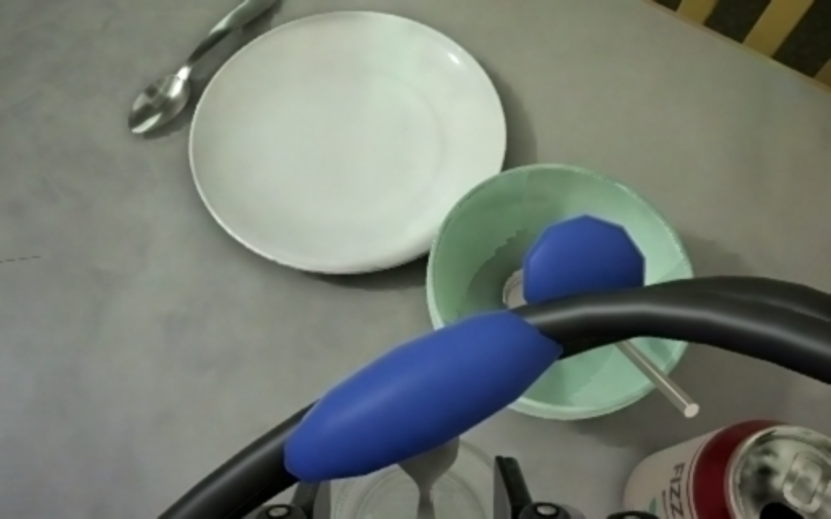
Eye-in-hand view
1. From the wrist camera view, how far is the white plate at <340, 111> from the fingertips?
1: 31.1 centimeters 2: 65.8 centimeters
1
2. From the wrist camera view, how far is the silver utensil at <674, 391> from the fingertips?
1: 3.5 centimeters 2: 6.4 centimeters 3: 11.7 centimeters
3
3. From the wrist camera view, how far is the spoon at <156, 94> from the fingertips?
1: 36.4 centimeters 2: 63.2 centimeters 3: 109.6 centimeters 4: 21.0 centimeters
1
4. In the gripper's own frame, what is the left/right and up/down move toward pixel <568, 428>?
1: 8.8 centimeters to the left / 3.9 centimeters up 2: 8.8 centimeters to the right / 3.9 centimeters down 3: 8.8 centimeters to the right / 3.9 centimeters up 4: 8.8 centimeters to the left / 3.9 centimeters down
2
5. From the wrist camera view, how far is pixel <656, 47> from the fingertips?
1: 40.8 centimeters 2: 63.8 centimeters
1
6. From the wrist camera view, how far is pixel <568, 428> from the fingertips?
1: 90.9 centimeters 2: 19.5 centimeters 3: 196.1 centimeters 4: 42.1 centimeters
2
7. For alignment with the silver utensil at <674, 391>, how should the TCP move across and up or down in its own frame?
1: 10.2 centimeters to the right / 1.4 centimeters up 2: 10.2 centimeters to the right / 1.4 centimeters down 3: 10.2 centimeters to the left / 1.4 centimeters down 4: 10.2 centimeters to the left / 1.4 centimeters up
1
